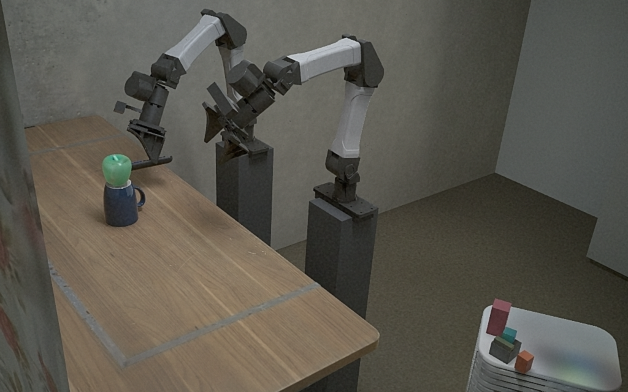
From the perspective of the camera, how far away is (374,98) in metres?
3.160

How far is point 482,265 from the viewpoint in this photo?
3.145m

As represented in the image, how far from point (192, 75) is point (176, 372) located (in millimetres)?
1550

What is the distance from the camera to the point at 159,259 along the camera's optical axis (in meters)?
1.484

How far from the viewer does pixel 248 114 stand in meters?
1.462

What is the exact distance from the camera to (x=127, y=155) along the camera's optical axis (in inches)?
78.25

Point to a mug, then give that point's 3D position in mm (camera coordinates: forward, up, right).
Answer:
(119, 216), at (1586, -52, -489)

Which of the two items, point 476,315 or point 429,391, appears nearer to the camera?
point 429,391

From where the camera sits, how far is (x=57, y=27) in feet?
6.850

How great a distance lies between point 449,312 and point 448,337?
180 millimetres

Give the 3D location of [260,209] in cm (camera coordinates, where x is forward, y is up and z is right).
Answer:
(218.8, -4.8, -18.6)

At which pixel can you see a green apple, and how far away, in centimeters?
[119, 168], 153.4 centimeters

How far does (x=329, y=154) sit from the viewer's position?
5.602ft

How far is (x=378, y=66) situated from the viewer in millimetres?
1585

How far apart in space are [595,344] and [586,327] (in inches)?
2.76

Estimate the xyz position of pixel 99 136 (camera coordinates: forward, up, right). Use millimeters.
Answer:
(2113, 200, -719)

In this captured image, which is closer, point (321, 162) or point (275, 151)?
point (275, 151)

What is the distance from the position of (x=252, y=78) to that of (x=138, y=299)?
0.543 m

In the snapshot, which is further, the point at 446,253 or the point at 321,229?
the point at 446,253
